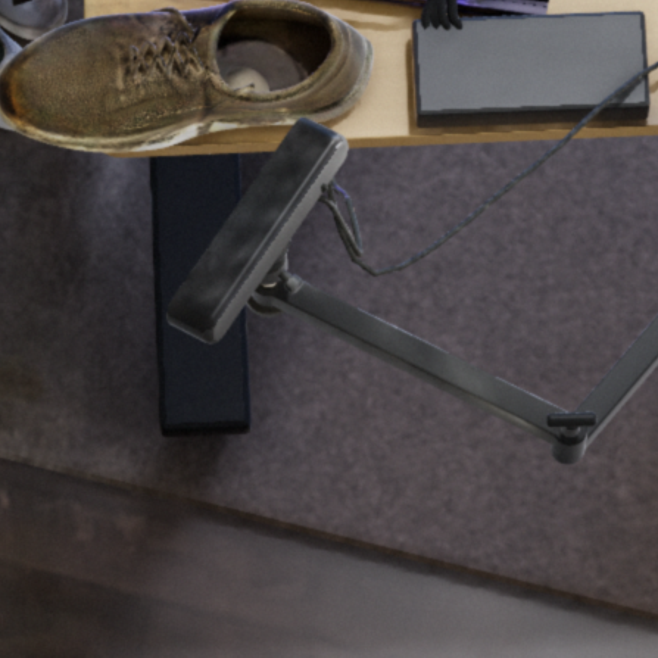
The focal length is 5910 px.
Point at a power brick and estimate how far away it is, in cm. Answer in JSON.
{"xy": [473, 62], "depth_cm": 454.4}
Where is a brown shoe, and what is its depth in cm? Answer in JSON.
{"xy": [41, 94], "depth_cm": 452.4}
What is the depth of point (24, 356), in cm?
534.1
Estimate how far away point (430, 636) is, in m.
5.249
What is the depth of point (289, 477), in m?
5.294
